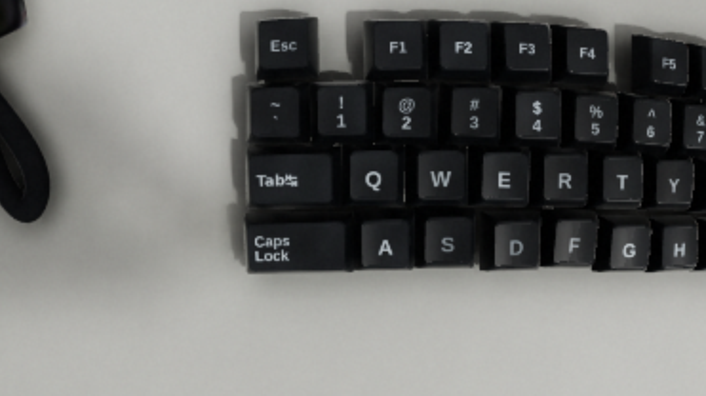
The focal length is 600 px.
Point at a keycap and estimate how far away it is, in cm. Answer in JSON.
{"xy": [472, 118], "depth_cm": 15.7}
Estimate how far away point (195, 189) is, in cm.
17.0
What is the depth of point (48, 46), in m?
0.157
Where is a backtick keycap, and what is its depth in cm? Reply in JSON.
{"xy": [269, 115], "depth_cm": 15.5}
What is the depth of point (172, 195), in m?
0.170
